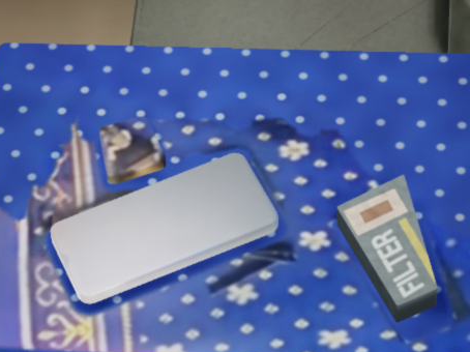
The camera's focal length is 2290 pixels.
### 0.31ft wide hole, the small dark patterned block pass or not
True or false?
True.

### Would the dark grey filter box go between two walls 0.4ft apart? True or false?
True.

